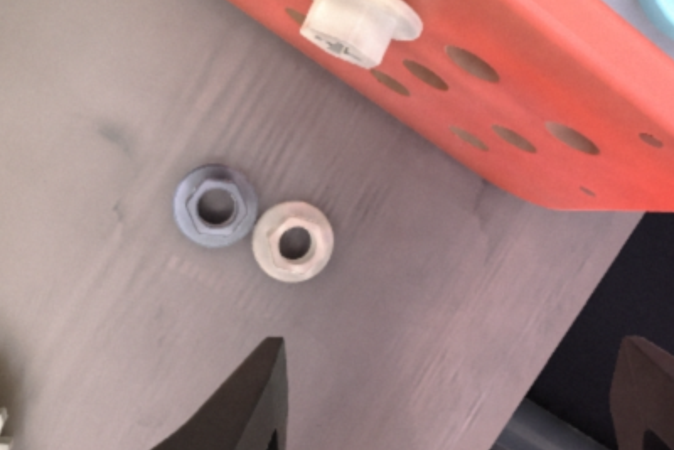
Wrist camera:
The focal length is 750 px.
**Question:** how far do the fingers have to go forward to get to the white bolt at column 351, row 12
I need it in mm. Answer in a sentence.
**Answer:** To be level with the white bolt at column 351, row 12, the gripper must still advance 79 mm.

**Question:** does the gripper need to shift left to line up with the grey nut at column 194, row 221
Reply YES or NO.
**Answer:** YES.

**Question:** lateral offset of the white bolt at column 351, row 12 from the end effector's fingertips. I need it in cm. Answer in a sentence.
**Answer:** Centering the tool tip on the white bolt at column 351, row 12 calls for a sideways translation of 1.7 cm to the left.

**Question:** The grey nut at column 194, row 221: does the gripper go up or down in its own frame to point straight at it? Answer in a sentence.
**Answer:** In gripper coordinates, the vertical direction toward the grey nut at column 194, row 221 is down.

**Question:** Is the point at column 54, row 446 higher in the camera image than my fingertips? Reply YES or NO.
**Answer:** NO.

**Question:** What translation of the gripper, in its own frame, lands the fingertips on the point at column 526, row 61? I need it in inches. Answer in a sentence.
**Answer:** In the end effector's own frame, reaching the point at column 526, row 61 takes a move of 0.9 in to the right, 1.1 in up and 2.7 in forward.

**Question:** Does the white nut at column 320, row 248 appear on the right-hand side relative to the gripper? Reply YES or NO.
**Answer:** NO.

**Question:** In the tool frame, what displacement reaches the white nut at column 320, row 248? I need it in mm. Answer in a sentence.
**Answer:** In the end effector's own frame, reaching the white nut at column 320, row 248 takes a move of 32 mm to the left, 75 mm down and 151 mm forward.

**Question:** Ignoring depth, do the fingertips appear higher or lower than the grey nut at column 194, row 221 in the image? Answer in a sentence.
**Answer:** The fingertips are lower in the image.

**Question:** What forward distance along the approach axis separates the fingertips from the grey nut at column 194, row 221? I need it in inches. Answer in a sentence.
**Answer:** To be level with the grey nut at column 194, row 221, the gripper must still advance 5.7 in.

